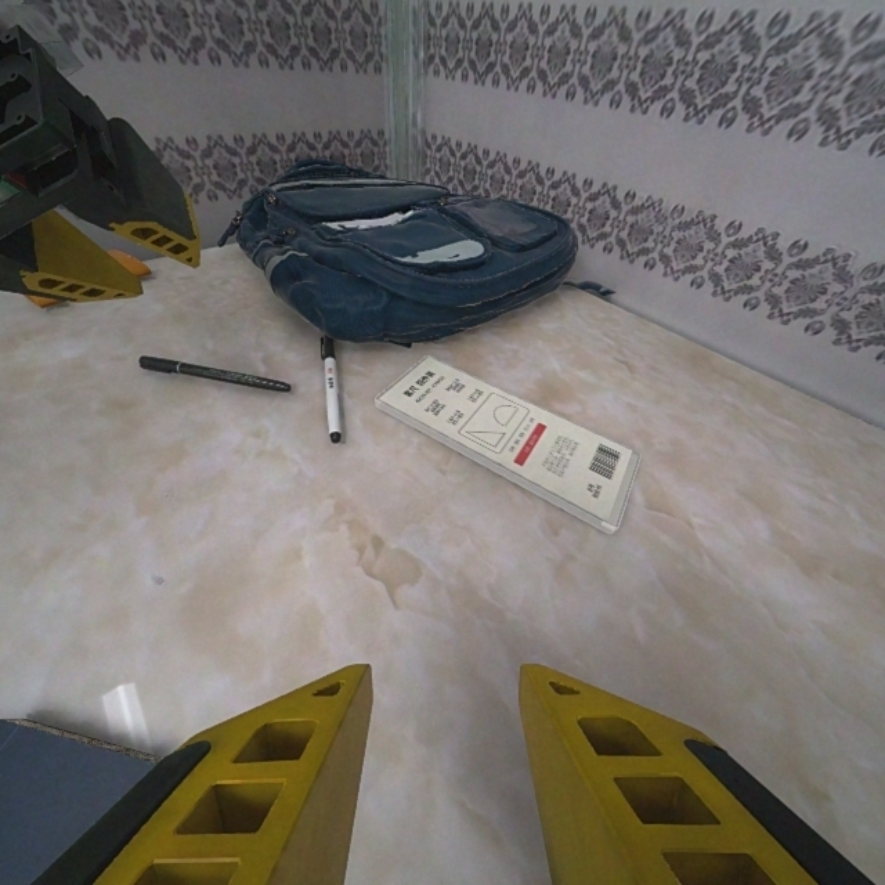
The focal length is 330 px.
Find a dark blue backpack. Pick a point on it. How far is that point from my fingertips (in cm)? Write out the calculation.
Where the fingertips would meet: at (445, 680), depth ≈ 8.5 cm
Dark blue backpack: at (353, 250), depth ≈ 29.9 cm
Ahead = object depth - fingertip depth = 29.9 - 8.5 = 21.4 cm
Right of the fingertips ≈ -8.1 cm
Down from the fingertips ≈ -23.5 cm
Total distance = sqrt(ahead^2 + right^2 + down^2) = sqrt(21.4^2 + (-8.1)^2 + (-23.5)^2) = 32.8 cm
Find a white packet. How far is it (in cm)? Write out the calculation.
Pixel: (573, 461)
Edges: (396, 379), (629, 495)
Apparent span = sqrt((629 - 396)^2 + (495 - 379)^2) = 260 px
Physical span ≈ 20.3 cm
Depth = focal length * physical span / apparent span = 330 * 20.3 / 260 = 25.8 cm
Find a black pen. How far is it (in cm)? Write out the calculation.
Pixel: (271, 385)
Edges: (177, 367), (291, 388)
Apparent span = sqrt((291 - 177)^2 + (388 - 367)^2) = 116 px
Physical span ≈ 10.1 cm
Depth = focal length * physical span / apparent span = 330 * 10.1 / 116 = 28.7 cm
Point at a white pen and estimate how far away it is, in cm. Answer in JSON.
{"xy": [336, 433], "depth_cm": 24.8}
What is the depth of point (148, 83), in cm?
38.0
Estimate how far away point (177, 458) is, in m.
0.235
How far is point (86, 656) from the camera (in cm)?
16.0
